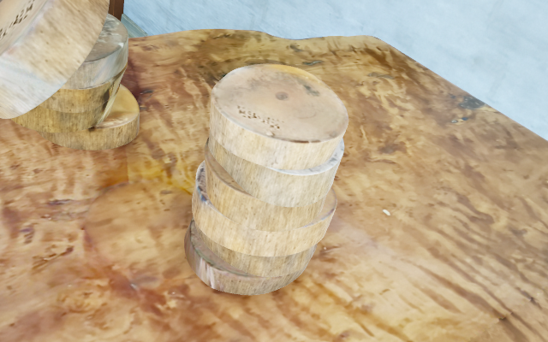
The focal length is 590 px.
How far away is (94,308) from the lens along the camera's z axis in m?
0.316

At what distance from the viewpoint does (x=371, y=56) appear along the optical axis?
62.7 cm

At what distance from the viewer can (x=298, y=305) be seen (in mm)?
347

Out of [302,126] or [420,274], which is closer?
[302,126]

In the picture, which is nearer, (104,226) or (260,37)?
(104,226)

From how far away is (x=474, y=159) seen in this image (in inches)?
20.20

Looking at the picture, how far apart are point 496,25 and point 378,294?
3.273 ft

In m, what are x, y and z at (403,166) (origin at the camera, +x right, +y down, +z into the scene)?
(0.105, -0.004, 0.482)

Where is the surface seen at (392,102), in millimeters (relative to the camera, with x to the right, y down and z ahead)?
(112, -65, 561)

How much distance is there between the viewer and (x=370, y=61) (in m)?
0.618

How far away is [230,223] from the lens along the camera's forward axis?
1.019ft

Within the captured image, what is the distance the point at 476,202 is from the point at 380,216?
0.300 ft

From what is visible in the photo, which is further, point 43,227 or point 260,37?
point 260,37

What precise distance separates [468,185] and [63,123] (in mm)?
312

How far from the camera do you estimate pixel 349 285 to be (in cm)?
36.8

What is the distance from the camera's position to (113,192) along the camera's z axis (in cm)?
38.7

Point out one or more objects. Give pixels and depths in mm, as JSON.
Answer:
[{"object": "wood slice", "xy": [274, 111], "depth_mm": 292}]

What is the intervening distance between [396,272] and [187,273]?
0.446 feet
